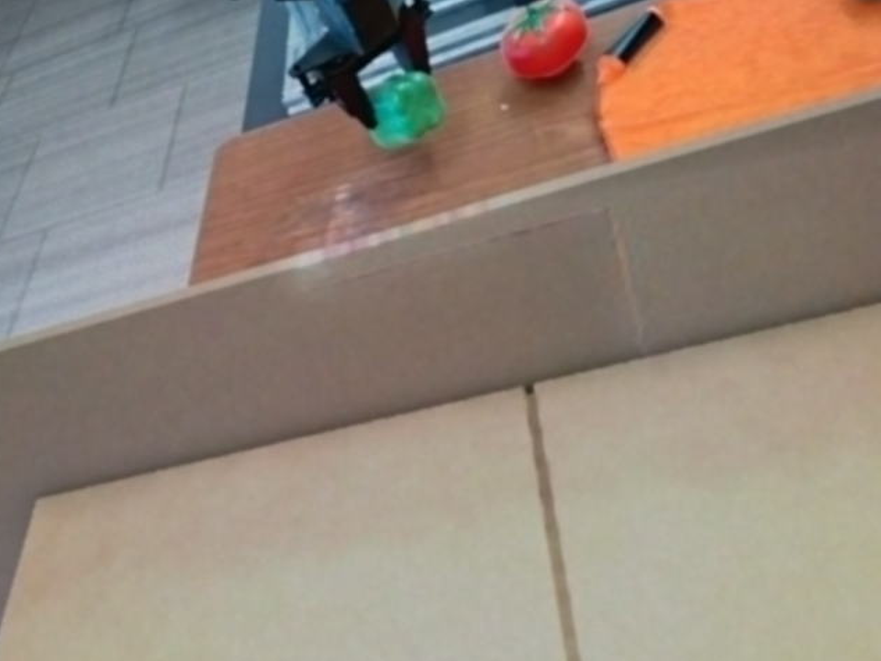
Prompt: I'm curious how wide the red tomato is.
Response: 58 mm

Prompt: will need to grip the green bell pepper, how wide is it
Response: 43 mm

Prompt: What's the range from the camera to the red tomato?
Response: 559 mm

